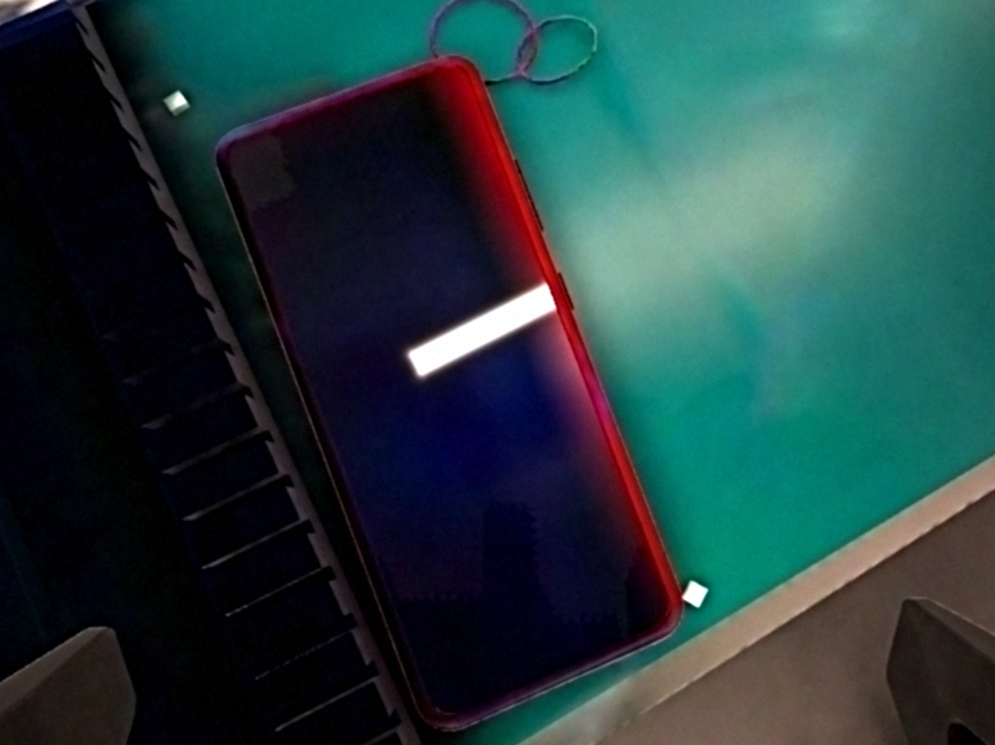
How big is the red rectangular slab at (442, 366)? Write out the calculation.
Physical size ≈ 17.1 cm
Edge pixels: (339, 91), (561, 683)
Size in the image = √((561 − 339)² + (683 − 91)²) = 632 px
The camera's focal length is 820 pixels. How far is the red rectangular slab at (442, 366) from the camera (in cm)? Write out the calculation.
Distance = focal length × physical size ÷ size in the image = 820 × 17.1 ÷ 632 = 22.2 cm
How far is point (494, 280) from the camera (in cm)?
22.4
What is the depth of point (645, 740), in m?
0.785
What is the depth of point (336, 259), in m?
0.224
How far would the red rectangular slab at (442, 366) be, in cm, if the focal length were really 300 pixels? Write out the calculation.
Distance = focal length × physical size ÷ size in the image = 300 × 17.1 ÷ 632 = 8.1 cm
